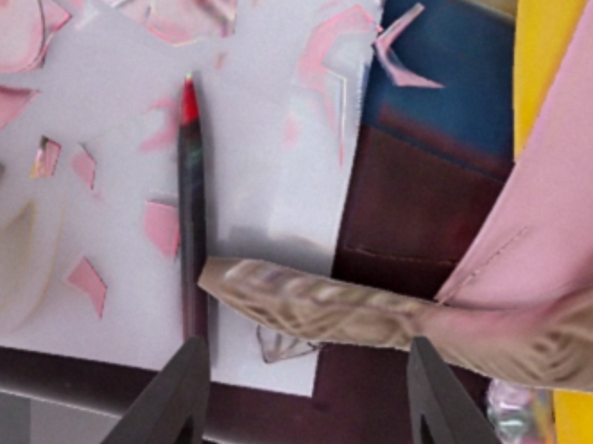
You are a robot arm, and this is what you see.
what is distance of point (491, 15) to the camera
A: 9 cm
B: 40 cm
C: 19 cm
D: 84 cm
C
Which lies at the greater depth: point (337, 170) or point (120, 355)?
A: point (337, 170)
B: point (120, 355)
B
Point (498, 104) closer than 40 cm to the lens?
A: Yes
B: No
A
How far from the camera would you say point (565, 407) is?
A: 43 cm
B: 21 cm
B
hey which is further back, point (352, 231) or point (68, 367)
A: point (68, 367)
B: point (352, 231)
A
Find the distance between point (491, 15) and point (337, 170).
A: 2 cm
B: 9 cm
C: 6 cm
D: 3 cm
B
